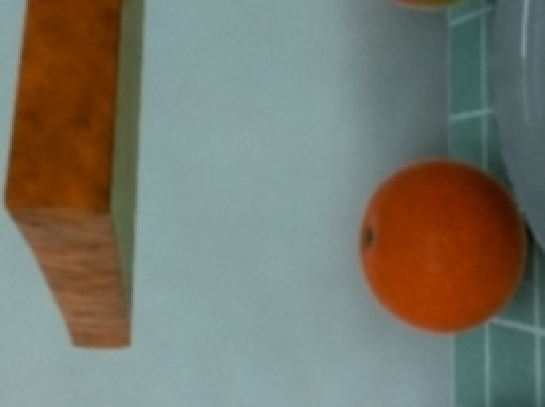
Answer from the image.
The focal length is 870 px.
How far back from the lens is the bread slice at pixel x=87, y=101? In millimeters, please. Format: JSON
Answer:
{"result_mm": 126}
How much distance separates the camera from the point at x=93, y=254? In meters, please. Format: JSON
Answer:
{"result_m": 0.145}
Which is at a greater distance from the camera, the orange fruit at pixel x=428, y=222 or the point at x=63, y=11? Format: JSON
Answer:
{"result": "orange fruit at pixel x=428, y=222"}
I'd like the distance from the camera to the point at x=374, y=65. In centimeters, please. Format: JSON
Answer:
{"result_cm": 44.1}
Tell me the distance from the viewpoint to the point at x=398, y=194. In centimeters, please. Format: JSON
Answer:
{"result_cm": 36.4}
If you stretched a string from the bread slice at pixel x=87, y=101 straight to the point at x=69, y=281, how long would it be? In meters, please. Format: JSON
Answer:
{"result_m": 0.048}
